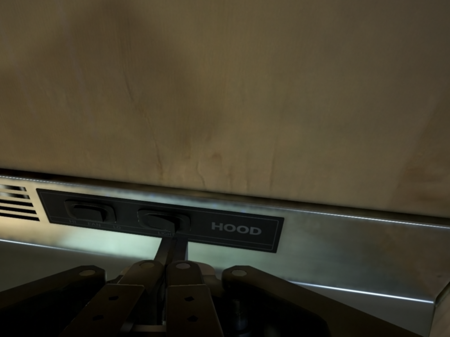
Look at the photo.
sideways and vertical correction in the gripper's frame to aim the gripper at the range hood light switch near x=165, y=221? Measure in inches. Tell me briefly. Shift 0.3 inches to the left and 0.4 inches up.
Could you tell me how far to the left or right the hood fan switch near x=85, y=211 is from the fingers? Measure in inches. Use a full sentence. Measured sideways from the fingers, the position of the hood fan switch near x=85, y=211 is 2.2 inches to the left.
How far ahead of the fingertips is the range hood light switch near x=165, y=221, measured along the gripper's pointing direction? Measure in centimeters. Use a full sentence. Projected onto the approach axis, the distance from the fingertips to the range hood light switch near x=165, y=221 comes to 2.6 centimeters.
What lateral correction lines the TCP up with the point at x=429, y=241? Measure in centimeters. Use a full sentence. I need to move sideways to line up with the point at x=429, y=241, and the move is 13.0 centimeters to the right.
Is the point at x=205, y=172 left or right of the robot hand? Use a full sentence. Relative to my fingers, the point at x=205, y=172 is on my right.
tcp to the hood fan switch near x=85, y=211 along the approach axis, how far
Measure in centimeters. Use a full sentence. The approach-axis offset between the TCP and the hood fan switch near x=85, y=211 is 3.3 centimeters.
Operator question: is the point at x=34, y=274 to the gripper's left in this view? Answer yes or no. Yes.
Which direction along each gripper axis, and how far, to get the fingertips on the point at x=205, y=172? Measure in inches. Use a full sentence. You'd move 0.6 inches to the right, 1.6 inches up and 0.5 inches forward.
